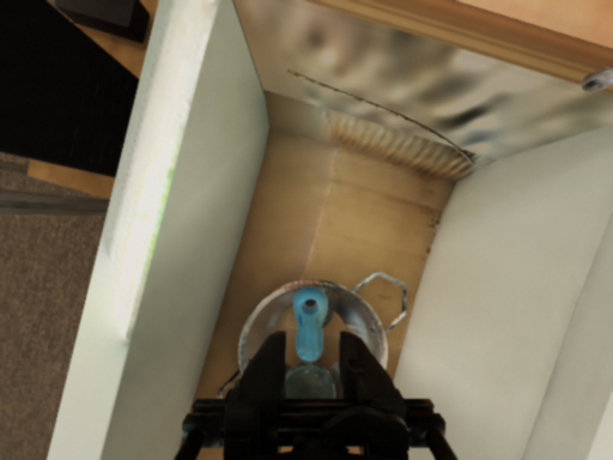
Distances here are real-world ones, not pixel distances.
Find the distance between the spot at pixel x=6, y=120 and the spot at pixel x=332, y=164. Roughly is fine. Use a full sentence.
A string stretched from the spot at pixel x=6, y=120 to the spot at pixel x=332, y=164 would measure 0.32 m.
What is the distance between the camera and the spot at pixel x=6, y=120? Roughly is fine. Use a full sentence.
In this image, the depth of the spot at pixel x=6, y=120 is roughly 0.20 m.
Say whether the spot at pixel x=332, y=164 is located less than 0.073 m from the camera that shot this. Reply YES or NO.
NO
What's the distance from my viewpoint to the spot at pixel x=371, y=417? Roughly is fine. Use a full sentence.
Measured from the camera, the spot at pixel x=371, y=417 is 0.07 m away.
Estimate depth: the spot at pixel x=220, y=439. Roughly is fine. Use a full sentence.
Measured from the camera, the spot at pixel x=220, y=439 is 0.08 m away.
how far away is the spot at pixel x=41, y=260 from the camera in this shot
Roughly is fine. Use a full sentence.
The depth of the spot at pixel x=41, y=260 is 0.59 m.
